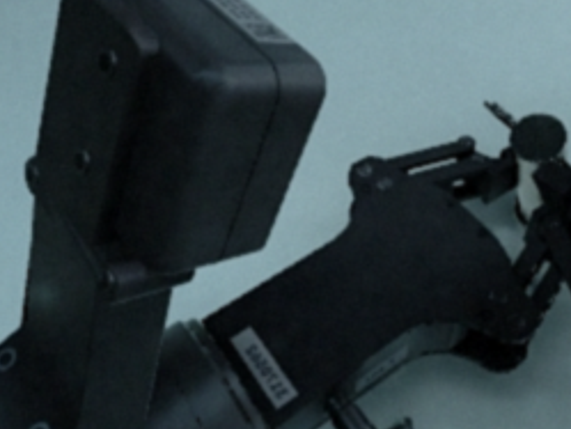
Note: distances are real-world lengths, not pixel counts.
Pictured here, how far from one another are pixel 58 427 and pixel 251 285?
165 millimetres

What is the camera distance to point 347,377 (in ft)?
0.643

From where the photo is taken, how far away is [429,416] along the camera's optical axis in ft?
0.830

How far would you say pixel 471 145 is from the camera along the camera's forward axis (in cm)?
24.7

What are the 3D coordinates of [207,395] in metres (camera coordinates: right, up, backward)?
(-0.019, -0.048, -0.181)

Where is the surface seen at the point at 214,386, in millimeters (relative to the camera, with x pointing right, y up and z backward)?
(-18, -46, -182)

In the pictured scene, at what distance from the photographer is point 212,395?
18.1cm

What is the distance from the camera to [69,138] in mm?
118

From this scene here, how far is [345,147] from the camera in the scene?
0.316 m

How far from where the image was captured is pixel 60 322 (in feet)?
0.452

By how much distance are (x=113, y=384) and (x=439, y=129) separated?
20.7 centimetres

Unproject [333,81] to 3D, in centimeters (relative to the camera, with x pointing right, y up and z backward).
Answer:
(2.6, 6.9, -33.4)

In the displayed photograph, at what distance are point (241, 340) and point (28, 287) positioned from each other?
0.070 meters

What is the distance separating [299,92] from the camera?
103 millimetres

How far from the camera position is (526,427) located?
0.237 metres
